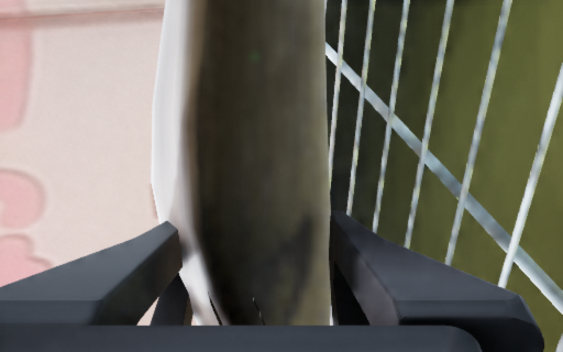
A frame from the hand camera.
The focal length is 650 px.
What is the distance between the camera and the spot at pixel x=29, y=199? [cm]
58.7cm

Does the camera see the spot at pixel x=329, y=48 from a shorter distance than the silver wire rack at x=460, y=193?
No

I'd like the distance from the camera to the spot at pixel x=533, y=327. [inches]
3.4in

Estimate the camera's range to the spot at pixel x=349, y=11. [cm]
30.1cm

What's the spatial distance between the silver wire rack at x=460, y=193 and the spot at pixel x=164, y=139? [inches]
3.9in

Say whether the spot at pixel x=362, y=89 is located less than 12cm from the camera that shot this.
No

